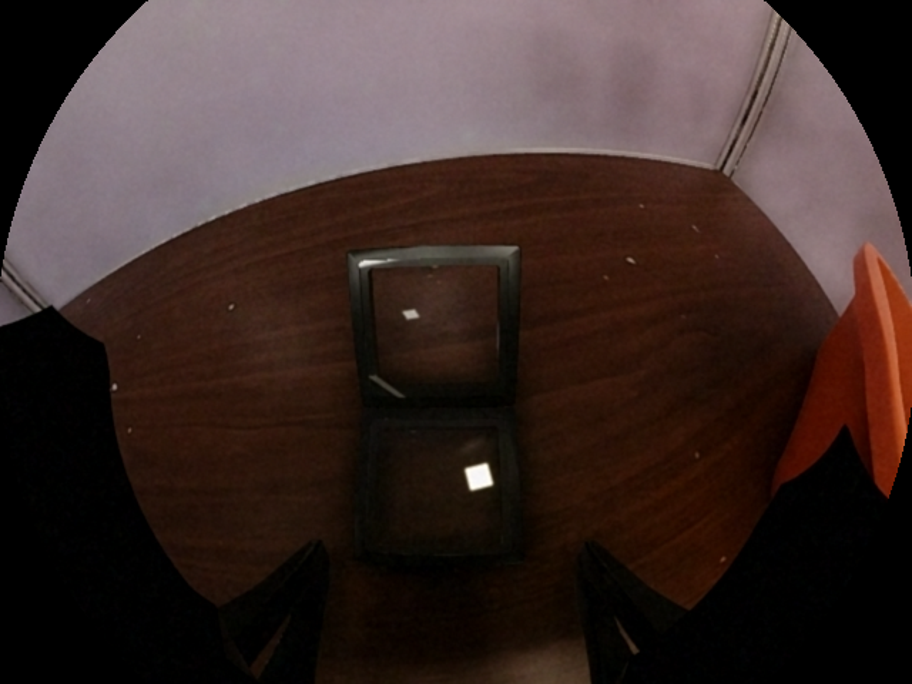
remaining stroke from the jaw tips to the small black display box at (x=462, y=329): 59 mm
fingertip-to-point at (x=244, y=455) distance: 117 mm
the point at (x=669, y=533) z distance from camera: 109 mm
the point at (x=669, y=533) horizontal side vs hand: right
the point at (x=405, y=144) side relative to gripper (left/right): left
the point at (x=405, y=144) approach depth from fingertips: 269 mm
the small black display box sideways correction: right by 4 mm
